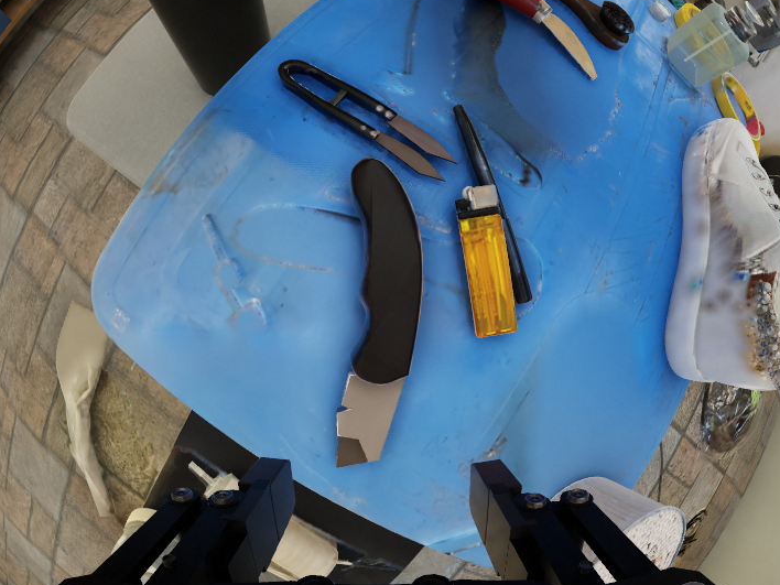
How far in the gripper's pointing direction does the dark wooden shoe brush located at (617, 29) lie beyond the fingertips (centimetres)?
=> The dark wooden shoe brush located at (617, 29): 10.0cm.
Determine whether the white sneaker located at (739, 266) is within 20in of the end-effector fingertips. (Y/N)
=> Y
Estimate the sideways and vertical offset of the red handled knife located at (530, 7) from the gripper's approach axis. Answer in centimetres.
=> You'd move 11.0cm right and 27.6cm up.
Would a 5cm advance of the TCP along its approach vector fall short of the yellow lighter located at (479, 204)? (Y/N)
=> Y
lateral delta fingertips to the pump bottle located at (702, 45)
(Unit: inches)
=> Best guess: 12.1in right.
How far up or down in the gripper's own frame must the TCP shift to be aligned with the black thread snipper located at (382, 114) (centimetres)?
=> The gripper should go 16.0cm up.
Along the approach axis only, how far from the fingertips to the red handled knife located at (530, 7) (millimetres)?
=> Approximately 95mm.
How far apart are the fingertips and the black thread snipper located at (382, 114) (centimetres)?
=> 18.4cm, roughly.
